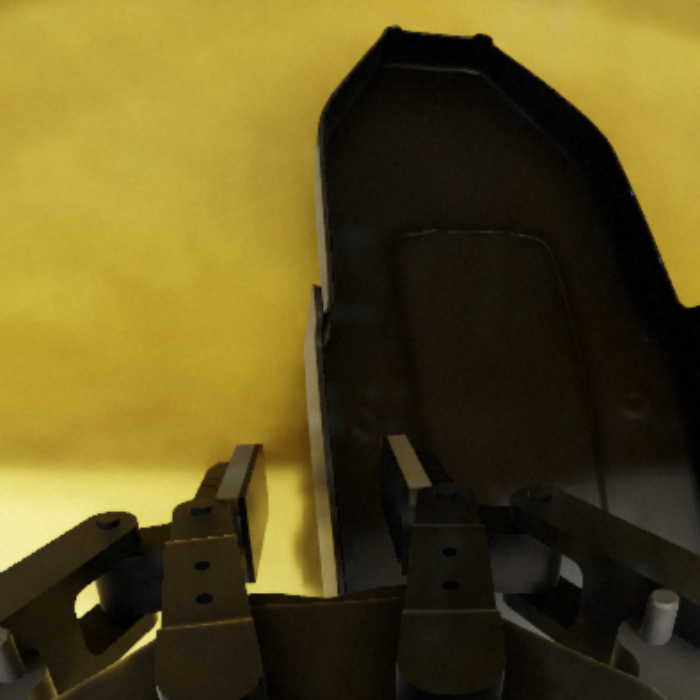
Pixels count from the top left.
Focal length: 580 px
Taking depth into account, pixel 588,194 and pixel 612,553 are one hundred ninety-one millimetres apart.
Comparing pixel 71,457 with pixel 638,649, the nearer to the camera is pixel 638,649.
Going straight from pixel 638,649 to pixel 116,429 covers one hundred seventy millimetres.
